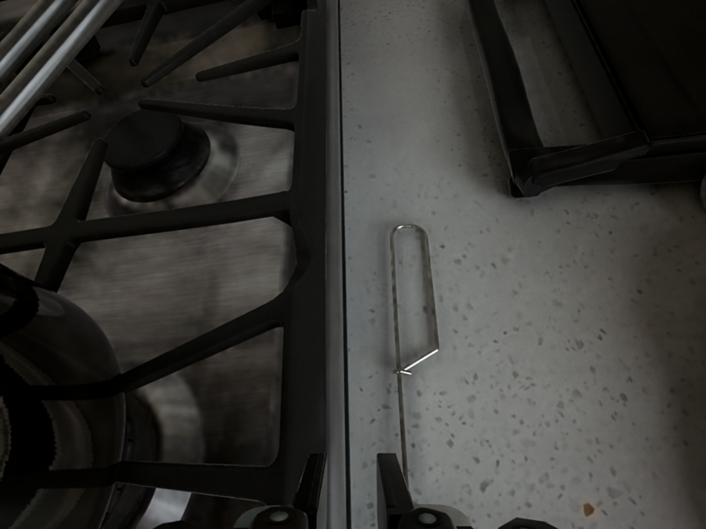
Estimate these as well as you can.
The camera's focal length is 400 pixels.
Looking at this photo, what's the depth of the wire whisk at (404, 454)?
174 mm from the camera.
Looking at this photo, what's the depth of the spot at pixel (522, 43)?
305 mm from the camera.
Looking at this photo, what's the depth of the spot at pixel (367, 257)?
238 mm from the camera.
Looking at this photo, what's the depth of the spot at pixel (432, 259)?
229 mm from the camera.
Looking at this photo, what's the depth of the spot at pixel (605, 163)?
208 mm from the camera.
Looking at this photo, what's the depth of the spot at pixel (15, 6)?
375 mm from the camera.
